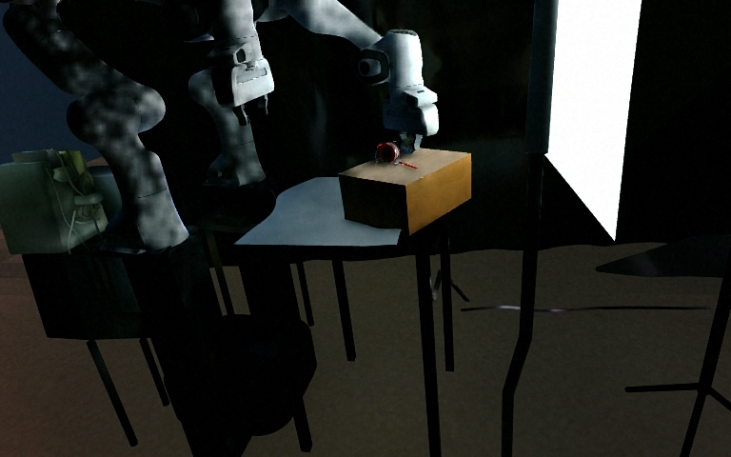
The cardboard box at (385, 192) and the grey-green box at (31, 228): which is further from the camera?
grey-green box

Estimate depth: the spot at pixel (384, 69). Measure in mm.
1147

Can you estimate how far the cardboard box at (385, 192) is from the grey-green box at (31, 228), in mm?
997

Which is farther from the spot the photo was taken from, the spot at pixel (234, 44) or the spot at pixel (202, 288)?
spot at pixel (202, 288)

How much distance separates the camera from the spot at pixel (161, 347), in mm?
1271

